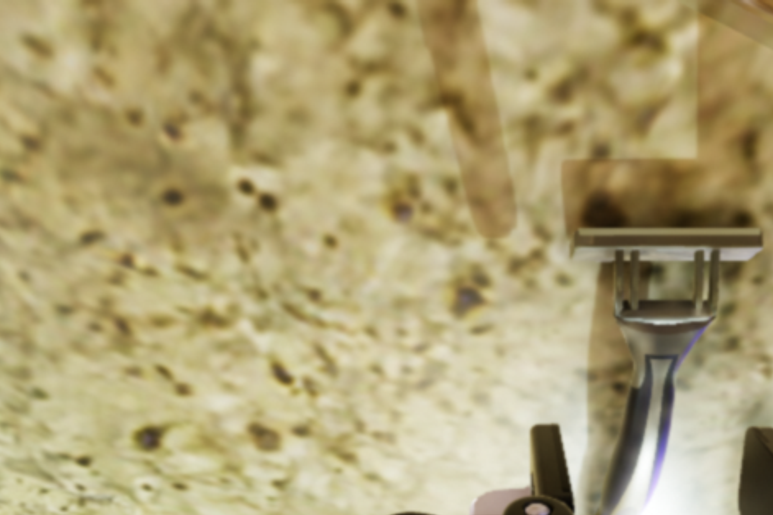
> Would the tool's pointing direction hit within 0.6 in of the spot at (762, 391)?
No.
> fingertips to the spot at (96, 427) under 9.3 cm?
No.
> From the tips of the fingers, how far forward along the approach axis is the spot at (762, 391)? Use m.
0.03 m.
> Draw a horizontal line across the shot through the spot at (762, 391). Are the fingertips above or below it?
Below.
